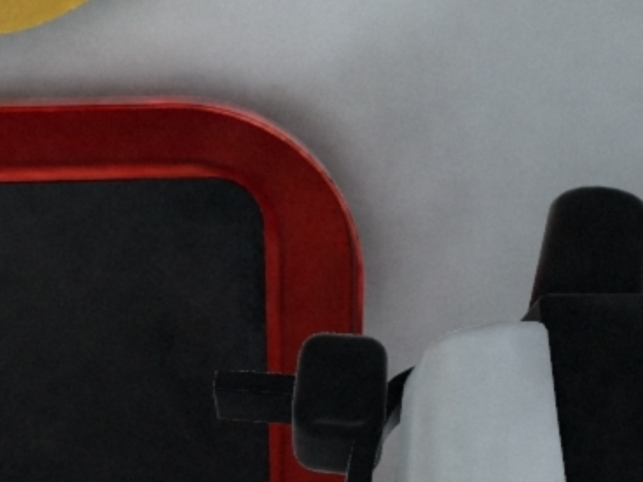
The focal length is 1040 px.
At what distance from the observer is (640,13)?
120mm

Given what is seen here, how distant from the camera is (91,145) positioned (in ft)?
0.381

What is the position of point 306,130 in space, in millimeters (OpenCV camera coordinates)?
(-2, -13, 121)

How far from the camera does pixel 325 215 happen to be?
0.119 metres

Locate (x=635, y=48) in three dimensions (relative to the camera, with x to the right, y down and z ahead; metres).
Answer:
(0.035, -0.022, 0.121)

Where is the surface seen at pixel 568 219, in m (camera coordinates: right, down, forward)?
(0.012, -0.001, 0.052)

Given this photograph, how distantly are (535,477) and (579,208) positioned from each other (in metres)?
0.015

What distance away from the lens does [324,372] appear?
5.6 cm

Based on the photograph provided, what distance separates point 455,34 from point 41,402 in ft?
0.218

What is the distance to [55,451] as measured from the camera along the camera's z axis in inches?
5.08

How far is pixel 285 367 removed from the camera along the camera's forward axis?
128 mm

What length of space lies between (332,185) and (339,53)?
0.68 inches

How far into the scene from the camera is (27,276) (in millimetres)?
121

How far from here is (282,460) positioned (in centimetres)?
13.3

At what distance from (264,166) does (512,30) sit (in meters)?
0.032

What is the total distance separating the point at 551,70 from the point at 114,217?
53mm

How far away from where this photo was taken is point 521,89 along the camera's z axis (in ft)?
0.399
